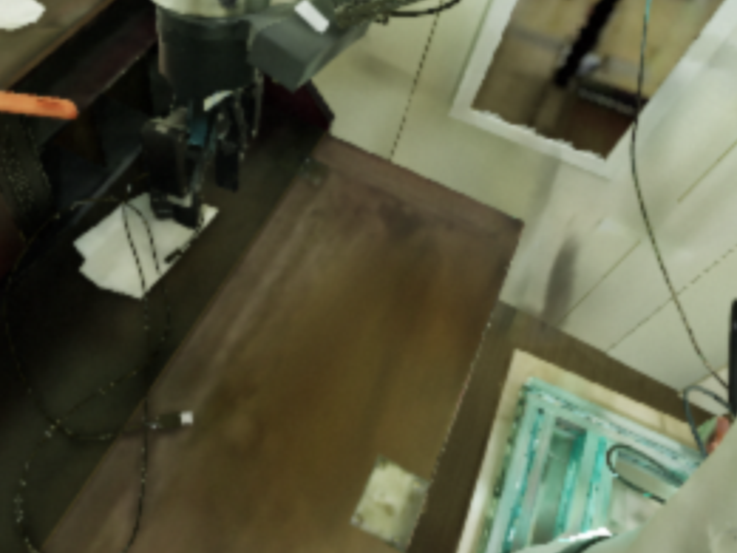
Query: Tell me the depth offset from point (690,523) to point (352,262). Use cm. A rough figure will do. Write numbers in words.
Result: Forty-four centimetres
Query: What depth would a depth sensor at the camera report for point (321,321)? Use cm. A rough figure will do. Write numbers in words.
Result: Eighty-one centimetres
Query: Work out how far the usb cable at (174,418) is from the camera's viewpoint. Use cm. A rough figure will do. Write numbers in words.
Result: Sixty-nine centimetres
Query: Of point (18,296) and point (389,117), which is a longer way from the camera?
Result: Point (389,117)
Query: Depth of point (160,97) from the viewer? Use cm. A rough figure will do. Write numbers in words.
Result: Ninety-four centimetres
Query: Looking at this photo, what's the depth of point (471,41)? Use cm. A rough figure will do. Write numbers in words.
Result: One hundred twenty-six centimetres
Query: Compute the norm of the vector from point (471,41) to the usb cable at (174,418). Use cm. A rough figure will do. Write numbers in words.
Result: Ninety-five centimetres
